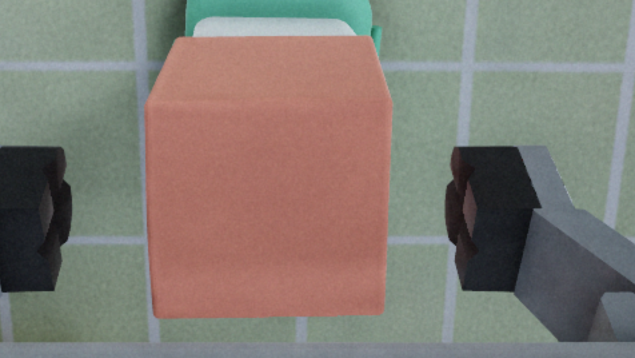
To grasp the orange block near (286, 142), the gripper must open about 3 centimetres.
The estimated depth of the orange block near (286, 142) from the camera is 12 centimetres.
